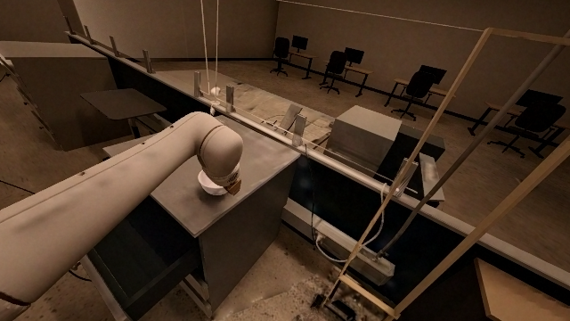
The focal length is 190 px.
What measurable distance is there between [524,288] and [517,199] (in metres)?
0.449

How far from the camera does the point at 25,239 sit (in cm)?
16.6

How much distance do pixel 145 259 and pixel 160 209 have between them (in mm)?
238

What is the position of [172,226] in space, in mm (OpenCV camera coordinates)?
(-493, 286, 821)

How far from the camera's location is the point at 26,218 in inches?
6.81

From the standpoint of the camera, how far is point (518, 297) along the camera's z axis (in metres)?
0.662

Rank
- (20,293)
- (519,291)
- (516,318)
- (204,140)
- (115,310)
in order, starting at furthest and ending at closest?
(519,291)
(516,318)
(115,310)
(204,140)
(20,293)

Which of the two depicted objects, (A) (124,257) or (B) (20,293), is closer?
(B) (20,293)

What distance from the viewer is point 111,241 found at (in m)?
0.729

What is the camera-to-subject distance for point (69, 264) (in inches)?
7.63

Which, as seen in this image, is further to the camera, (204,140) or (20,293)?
(204,140)

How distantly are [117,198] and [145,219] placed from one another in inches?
29.71

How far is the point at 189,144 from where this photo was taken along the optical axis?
0.322 metres

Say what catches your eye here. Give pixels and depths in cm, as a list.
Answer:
- small table (114,109): 146.2 cm

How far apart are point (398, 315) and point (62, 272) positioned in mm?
1237

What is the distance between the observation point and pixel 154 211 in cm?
86.2

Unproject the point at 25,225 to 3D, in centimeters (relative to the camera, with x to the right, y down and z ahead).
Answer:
(-23.5, 5.9, 17.0)

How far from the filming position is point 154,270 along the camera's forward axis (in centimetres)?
67.5
